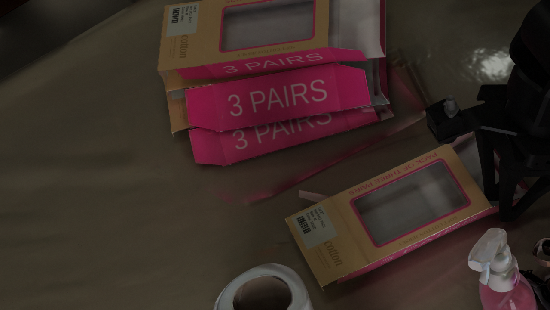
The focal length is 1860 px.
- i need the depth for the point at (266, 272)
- 1.45 m
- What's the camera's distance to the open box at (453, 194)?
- 1.66 m
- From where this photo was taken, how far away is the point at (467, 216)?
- 1.64 m
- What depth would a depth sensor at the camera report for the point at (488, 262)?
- 1.45 m
